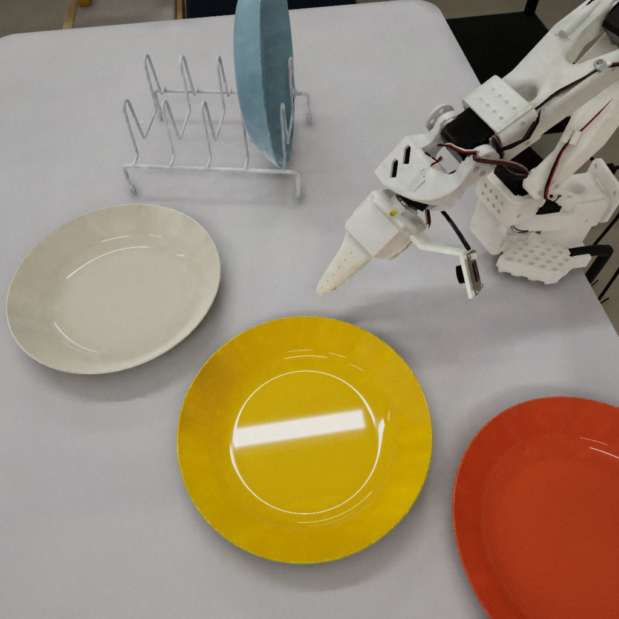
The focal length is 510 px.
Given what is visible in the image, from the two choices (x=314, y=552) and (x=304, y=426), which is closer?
(x=314, y=552)

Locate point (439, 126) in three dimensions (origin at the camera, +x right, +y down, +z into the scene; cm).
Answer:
(9.7, -13.7, 37.8)

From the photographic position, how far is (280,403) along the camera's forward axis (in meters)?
0.439

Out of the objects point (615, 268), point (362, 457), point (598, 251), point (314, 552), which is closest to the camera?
point (314, 552)

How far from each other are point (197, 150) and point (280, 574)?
1.598 feet

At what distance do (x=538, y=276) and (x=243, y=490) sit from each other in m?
0.341

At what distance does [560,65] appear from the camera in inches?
13.81

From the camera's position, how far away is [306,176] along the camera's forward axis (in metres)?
0.602

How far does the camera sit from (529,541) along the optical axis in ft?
1.226

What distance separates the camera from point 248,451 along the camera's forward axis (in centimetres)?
41.6

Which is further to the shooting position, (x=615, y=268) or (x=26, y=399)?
(x=615, y=268)

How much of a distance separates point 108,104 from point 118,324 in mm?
368

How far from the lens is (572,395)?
1.445 feet

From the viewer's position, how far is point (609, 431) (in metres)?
0.402

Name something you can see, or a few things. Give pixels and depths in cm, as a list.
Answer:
- cream plate (123, 264): 52.9 cm
- yellow plate (264, 462): 41.0 cm
- wire plate rack (199, 168): 55.0 cm

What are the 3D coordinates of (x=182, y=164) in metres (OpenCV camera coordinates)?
(-0.156, -0.178, 0.619)

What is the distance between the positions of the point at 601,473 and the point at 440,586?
0.159 metres

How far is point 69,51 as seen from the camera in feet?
2.514
